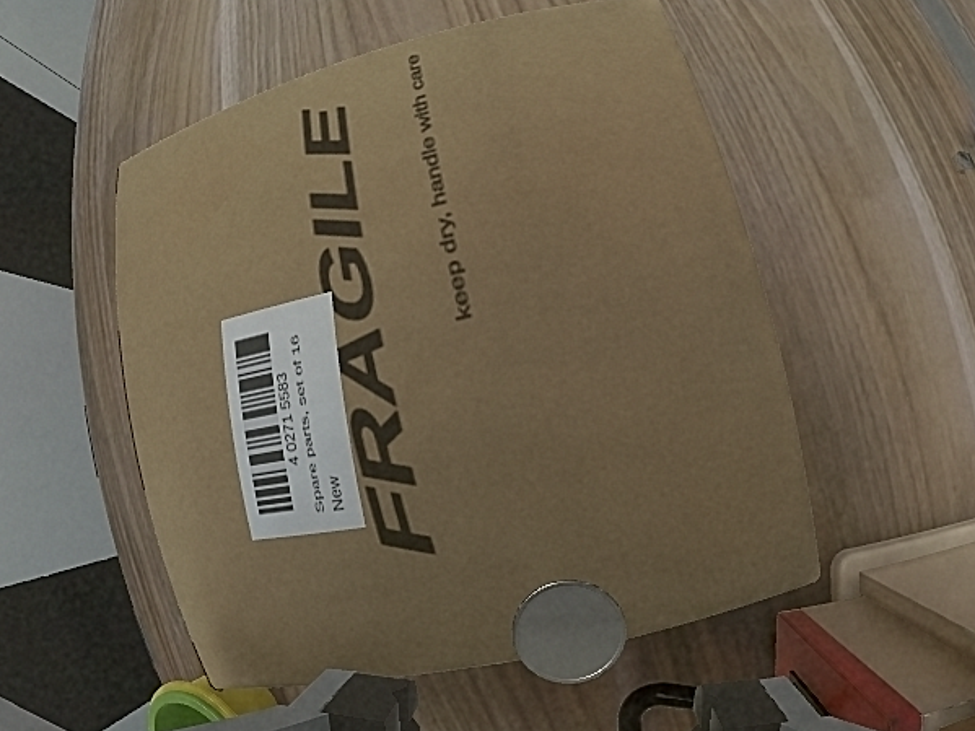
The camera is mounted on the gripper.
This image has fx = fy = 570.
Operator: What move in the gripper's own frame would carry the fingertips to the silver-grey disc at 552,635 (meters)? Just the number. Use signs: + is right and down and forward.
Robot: [0.00, 0.00, 0.03]
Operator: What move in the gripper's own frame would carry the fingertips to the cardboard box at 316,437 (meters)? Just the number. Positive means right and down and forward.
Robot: [-0.05, -0.05, 0.03]
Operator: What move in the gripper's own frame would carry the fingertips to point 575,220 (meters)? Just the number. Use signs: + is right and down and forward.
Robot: [0.00, -0.09, 0.03]
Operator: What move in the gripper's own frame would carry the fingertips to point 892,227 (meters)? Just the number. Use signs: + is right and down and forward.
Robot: [0.14, -0.13, 0.12]
